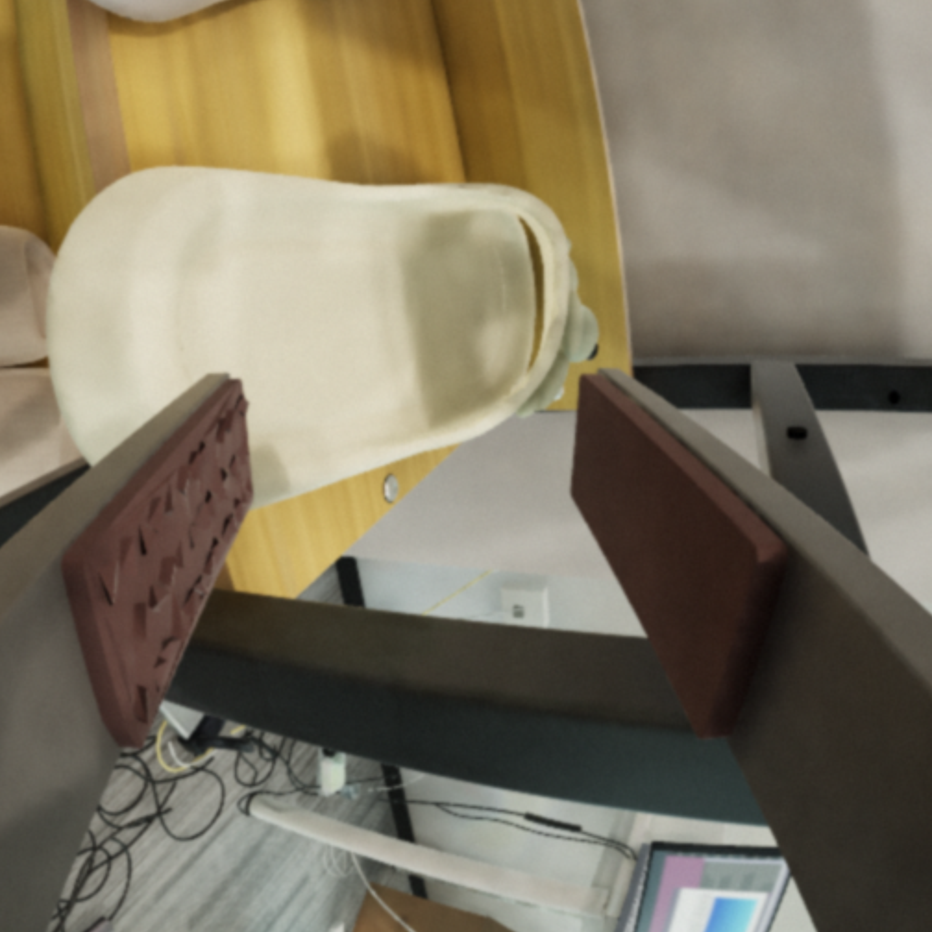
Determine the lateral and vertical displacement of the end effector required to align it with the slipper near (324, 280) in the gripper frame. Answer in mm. left: 23 and up: 14
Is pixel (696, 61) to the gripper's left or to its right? right
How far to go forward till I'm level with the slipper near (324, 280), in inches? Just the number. 3.7
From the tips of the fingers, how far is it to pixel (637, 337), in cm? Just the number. 32.2
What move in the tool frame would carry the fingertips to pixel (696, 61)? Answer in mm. right: 163, up: 137 and forward: 270
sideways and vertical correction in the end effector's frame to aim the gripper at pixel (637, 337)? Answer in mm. right: 141 and down: 31
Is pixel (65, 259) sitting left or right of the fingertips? left
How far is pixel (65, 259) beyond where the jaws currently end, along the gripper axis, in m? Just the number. 0.033
